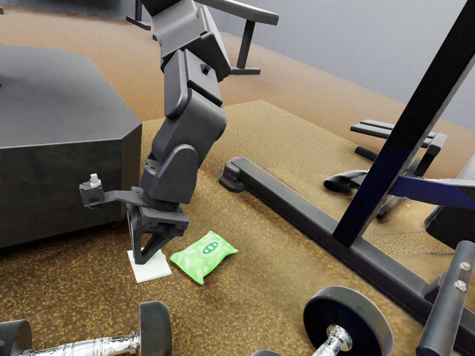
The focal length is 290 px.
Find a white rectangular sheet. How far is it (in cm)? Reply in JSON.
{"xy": [156, 263], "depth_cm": 44.7}
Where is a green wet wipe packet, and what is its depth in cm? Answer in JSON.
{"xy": [205, 262], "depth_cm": 63.7}
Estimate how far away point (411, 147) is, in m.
0.584
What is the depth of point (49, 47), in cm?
173.7
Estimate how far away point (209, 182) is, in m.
0.948
